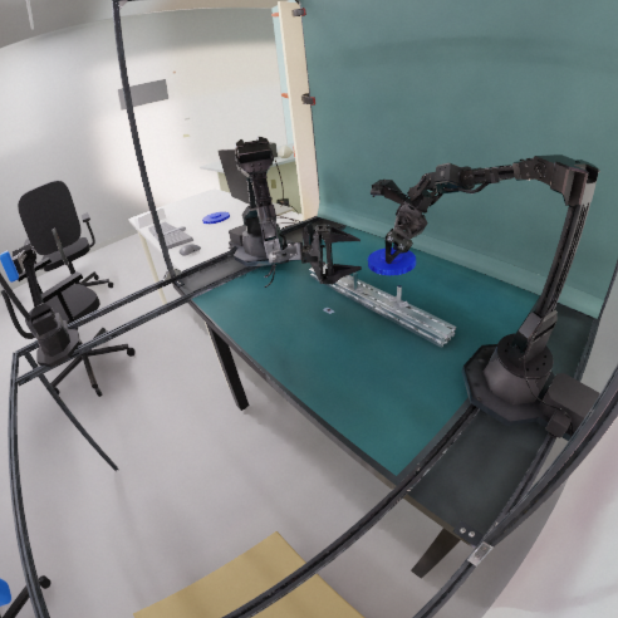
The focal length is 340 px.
Query: Looking at this photo, what's the depth of the surface at x=359, y=297?
Result: Around 94.0 centimeters.
Query: checking depth order, the large blue gear at x=377, y=265 or the surface at x=315, y=558 nearer the camera?
Result: The nearer one is the surface at x=315, y=558.
Query: When you look at this picture and think about how far things are from the camera, which would you say is nearer, the surface at x=163, y=216 or the silver aluminium rail at x=405, y=317?
Result: The silver aluminium rail at x=405, y=317, by the look of it.
Query: Depth reading at the surface at x=558, y=104?
Result: About 57.2 centimeters.
Query: Of the surface at x=358, y=388 and the surface at x=475, y=300, which one is farther from the camera?
Result: The more distant is the surface at x=475, y=300.
Query: Can you measure the surface at x=315, y=558 to the surface at x=163, y=216?
Result: approx 193.8 centimeters
Query: camera to the surface at x=538, y=91 distance pls
Result: Roughly 59.3 centimeters from the viewpoint.
